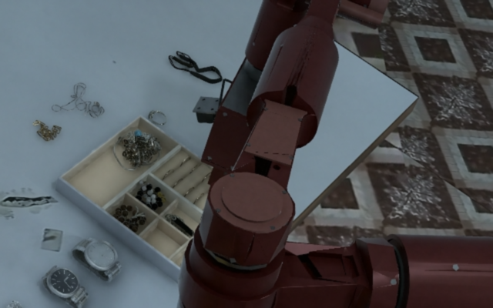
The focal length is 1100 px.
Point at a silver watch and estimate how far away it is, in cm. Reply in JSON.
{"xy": [91, 256], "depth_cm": 118.6}
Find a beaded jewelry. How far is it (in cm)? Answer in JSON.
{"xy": [161, 200], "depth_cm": 128.3}
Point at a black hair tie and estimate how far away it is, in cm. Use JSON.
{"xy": [189, 59], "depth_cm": 147.1}
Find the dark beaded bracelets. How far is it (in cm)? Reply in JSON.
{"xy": [129, 209], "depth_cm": 126.4}
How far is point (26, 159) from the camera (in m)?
1.29
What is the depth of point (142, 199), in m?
1.29
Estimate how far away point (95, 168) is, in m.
1.30
